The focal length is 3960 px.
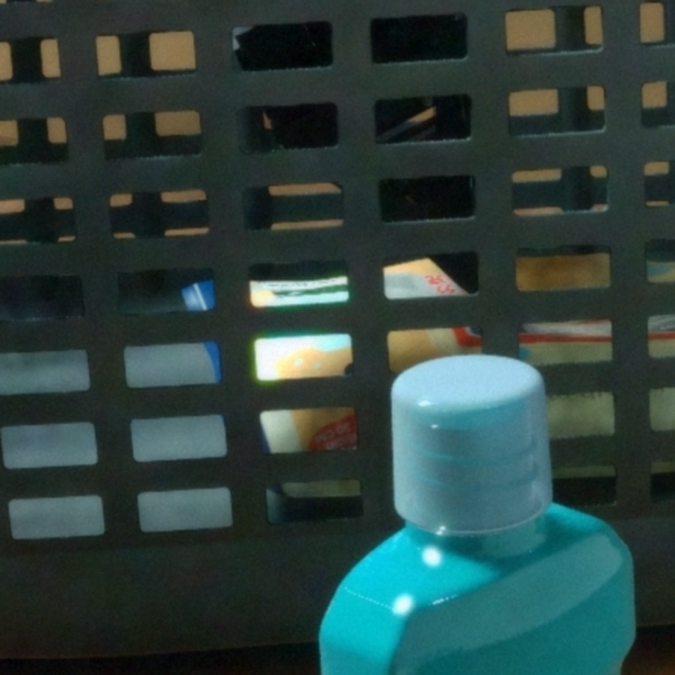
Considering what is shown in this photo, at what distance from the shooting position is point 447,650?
0.84 m

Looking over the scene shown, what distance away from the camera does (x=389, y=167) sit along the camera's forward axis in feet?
3.50

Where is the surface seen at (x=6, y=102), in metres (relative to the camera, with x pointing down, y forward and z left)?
(-0.063, 1.059, 0.088)

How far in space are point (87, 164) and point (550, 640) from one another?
26.0 cm

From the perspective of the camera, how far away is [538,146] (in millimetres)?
1065

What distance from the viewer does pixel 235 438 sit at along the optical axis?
1.10 meters

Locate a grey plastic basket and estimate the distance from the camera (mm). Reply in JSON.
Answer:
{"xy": [80, 426], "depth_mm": 1253}

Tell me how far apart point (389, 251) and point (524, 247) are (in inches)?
1.44

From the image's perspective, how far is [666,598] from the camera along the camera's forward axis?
3.697ft

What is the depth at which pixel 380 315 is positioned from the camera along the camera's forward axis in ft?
3.56

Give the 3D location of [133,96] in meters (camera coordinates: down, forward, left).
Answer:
(-0.064, 1.058, 0.054)

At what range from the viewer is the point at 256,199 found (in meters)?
1.32

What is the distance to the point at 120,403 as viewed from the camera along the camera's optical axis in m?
1.09
